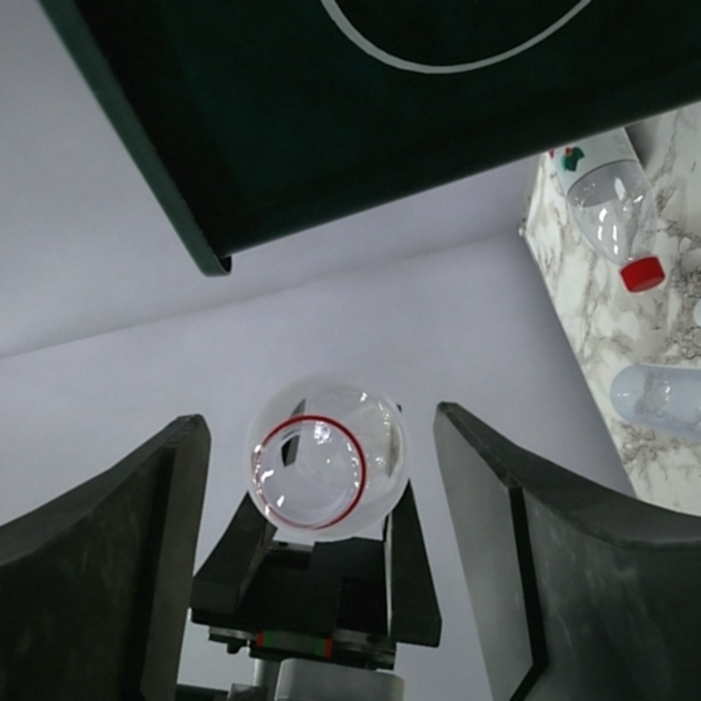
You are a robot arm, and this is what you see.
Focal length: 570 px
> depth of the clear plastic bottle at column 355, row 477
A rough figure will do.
The camera is 15 centimetres from the clear plastic bottle at column 355, row 477.
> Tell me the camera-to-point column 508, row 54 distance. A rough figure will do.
Around 24 centimetres.
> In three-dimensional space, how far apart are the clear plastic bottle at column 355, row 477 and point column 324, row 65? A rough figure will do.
approx 17 centimetres
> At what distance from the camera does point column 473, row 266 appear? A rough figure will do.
Approximately 90 centimetres.
